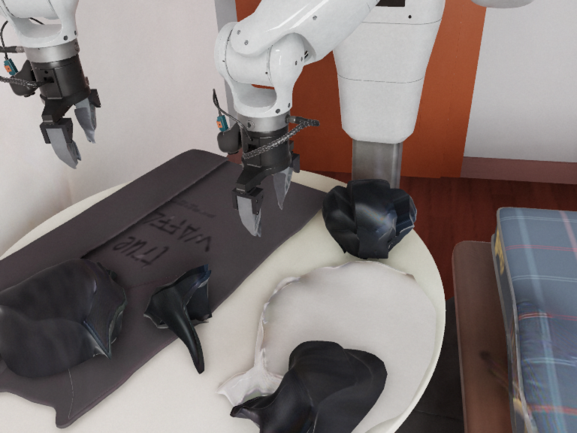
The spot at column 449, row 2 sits 211.6cm from the camera.
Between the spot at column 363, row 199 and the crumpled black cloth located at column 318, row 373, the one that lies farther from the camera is the spot at column 363, row 199.
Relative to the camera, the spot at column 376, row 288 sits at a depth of 86.9cm.
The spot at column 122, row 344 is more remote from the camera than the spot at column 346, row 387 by 14.7cm.
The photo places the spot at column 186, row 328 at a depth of 80.2cm.
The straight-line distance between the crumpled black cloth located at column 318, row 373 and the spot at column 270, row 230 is 39.9cm.
